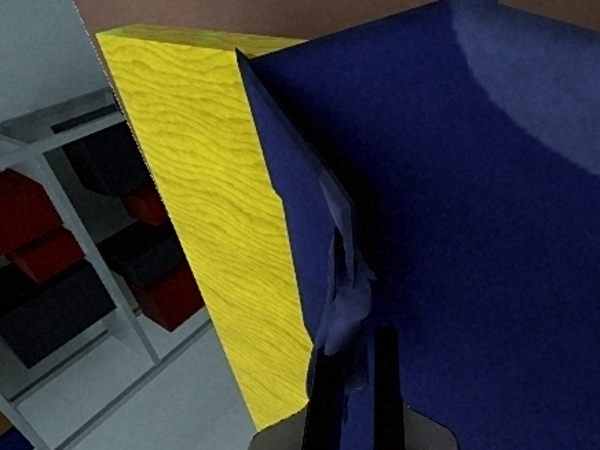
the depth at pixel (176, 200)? 24.5 cm.
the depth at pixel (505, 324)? 12.4 cm.
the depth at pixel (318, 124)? 13.2 cm.
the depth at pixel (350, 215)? 10.1 cm.
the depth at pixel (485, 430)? 16.1 cm.
